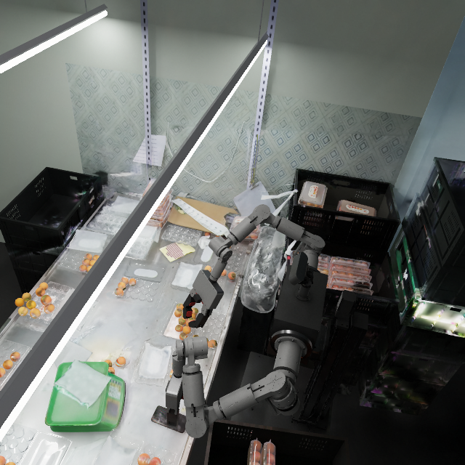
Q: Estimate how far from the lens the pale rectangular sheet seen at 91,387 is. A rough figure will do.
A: Depth: 1.9 m.
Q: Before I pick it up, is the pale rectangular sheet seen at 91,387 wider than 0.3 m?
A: No
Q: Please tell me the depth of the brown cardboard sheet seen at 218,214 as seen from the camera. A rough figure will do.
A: 2.9 m from the camera.
